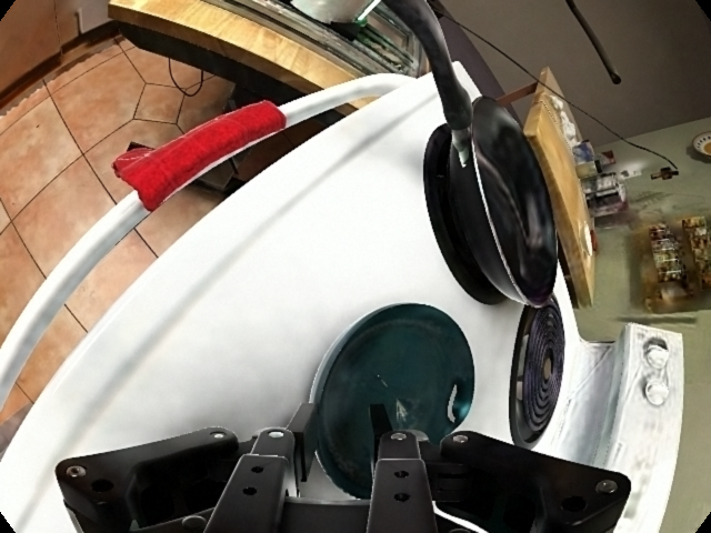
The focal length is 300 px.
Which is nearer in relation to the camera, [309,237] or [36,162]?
[309,237]

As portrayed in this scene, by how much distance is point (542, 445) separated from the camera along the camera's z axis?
35.2 centimetres

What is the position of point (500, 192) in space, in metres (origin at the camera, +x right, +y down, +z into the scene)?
(0.151, -0.077, 0.279)

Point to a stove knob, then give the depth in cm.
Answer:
(653, 392), 27.4 cm

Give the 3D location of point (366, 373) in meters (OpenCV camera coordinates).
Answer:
(0.006, 0.062, 0.166)

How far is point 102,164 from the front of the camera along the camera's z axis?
0.722m

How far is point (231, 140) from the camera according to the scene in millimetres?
191

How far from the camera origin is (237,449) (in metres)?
0.076

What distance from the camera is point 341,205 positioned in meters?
0.174

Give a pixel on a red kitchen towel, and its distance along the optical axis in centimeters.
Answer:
[230, 137], 18.9 centimeters

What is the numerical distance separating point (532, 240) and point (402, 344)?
0.237m

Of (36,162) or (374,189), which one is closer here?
(374,189)

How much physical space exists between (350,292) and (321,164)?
0.248 feet

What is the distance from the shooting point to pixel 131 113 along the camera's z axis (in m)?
0.783

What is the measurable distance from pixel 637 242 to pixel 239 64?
45.71 inches

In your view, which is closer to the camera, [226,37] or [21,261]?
[226,37]

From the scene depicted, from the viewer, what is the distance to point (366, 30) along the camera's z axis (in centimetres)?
40.9

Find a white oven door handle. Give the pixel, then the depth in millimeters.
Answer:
[38,310], 106 millimeters

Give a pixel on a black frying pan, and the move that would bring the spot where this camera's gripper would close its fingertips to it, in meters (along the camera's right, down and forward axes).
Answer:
[482, 148], offset (0.136, -0.194, 0.145)

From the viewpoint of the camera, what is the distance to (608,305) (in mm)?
618

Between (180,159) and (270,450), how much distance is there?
18.2cm

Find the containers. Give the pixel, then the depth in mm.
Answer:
[666, 260], 477 mm
